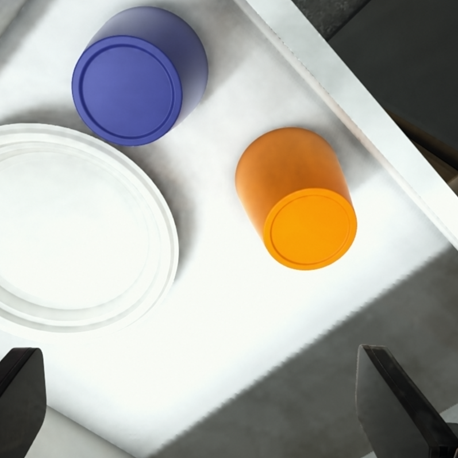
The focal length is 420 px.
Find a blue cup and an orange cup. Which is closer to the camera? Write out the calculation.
Blue cup: pixel (151, 62), depth ≈ 19.3 cm
Orange cup: pixel (308, 182), depth ≈ 22.3 cm
Compare the depths: 19.3 < 22.3
Closer to the camera: blue cup
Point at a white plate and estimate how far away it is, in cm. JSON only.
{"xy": [58, 207], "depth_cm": 29.4}
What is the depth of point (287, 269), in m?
0.333
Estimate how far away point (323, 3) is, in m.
0.898
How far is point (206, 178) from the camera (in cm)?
30.0
